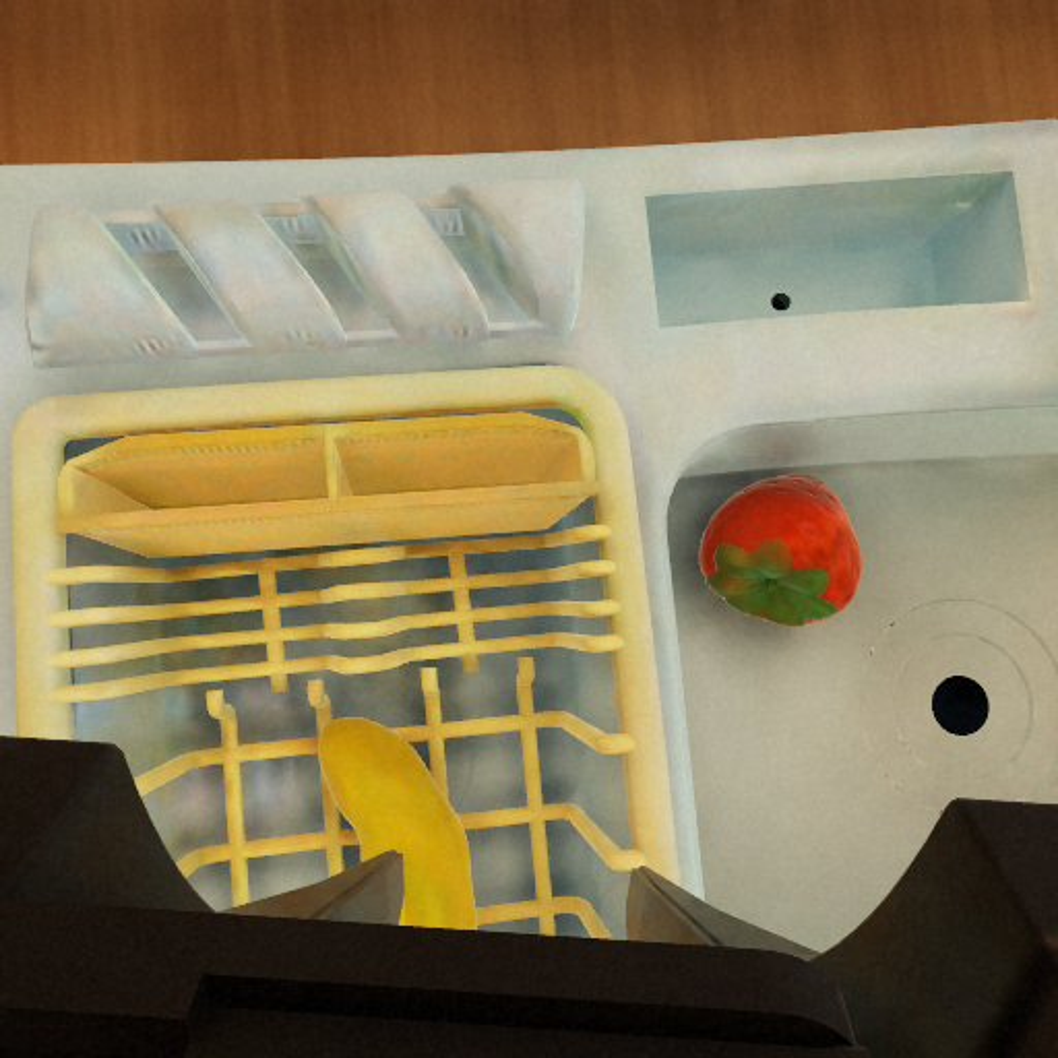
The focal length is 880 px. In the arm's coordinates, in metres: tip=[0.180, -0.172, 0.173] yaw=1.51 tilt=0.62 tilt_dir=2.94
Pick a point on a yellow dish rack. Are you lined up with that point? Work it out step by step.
Yellow dish rack: at (182, 492)
Spot straight below the gripper: (489, 783)
Gap right in the image ≈ -0.080 m
Gap up in the image ≈ 0.070 m
Image right, in the arm's axes = (cos(yaw), sin(yaw)) = (cos(1.51), sin(1.51)) = (0.061, 0.998)
Image up, in the arm's axes = (-sin(yaw), cos(yaw)) = (-0.998, 0.061)
Move = gap right × image right + gap up × image up = -0.080 × (0.061, 0.998) + 0.070 × (-0.998, 0.061) = (-0.075, -0.076) m
New position = tip + move = (0.180, -0.172) + (-0.075, -0.076) = (0.105, -0.248) m
Length of the move = √((-0.075)² + (-0.076)²) = 0.107 m
Lined up (within 0.02 m)? 0.107 ≥ 0.02, so no
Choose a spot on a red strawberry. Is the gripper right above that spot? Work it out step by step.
Red strawberry: at (784, 540)
Spot straight below the gripper: (489, 783)
Gap right in the image ≈ 0.067 m
Gap up in the image ≈ 0.069 m
Image right, in the arm's axes = (cos(yaw), sin(yaw)) = (cos(1.51), sin(1.51)) = (0.061, 0.998)
Image up, in the arm's axes = (-sin(yaw), cos(yaw)) = (-0.998, 0.061)
Move = gap right × image right + gap up × image up = 0.067 × (0.061, 0.998) + 0.069 × (-0.998, 0.061) = (-0.065, 0.071) m
New position = tip + move = (0.180, -0.172) + (-0.065, 0.071) = (0.115, -0.101) m
Length of the move = √((-0.065)² + 0.071²) = 0.096 m
Lined up (within 0.02 m)? 0.096 ≥ 0.02, so no
